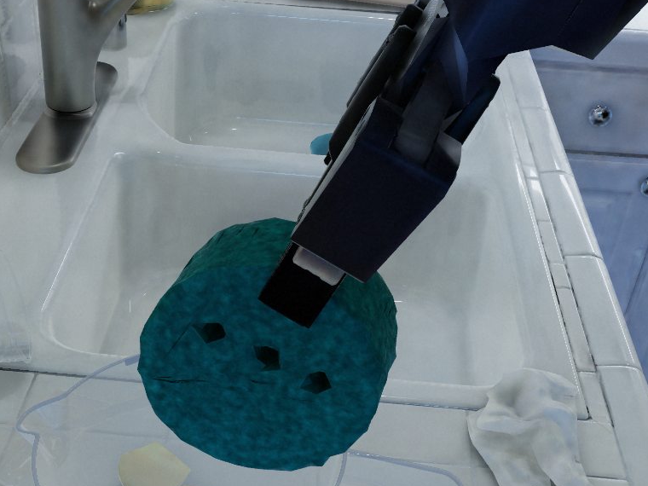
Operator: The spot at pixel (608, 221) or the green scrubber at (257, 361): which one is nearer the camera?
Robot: green scrubber at (257, 361)
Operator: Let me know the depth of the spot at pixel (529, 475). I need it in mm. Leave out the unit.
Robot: 644
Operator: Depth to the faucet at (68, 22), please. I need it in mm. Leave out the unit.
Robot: 957
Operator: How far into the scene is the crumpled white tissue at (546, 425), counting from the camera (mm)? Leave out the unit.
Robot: 656
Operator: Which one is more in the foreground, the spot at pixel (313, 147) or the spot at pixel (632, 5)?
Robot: spot at pixel (632, 5)
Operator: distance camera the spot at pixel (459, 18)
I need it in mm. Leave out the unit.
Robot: 239
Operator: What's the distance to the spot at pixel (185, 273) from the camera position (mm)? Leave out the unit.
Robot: 332
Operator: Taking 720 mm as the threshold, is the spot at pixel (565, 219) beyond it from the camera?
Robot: Yes
